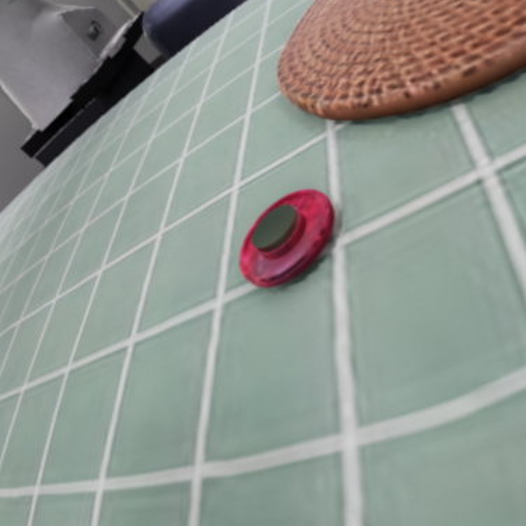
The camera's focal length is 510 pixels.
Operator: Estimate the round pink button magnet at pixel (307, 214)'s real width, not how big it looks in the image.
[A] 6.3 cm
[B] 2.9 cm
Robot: B
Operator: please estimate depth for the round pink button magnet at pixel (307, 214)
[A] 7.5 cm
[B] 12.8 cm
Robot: B
